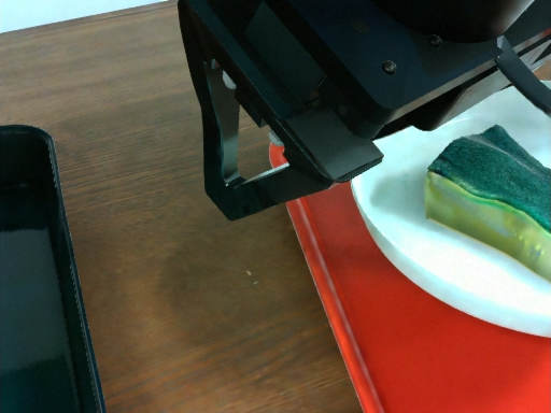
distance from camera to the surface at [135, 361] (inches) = 19.0
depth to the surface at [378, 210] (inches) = 18.1
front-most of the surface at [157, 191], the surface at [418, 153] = surface at [418, 153]
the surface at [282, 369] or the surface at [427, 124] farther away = surface at [282, 369]
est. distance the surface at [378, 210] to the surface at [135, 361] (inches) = 5.4
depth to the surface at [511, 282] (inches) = 16.6
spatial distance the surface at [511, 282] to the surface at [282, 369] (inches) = 4.8
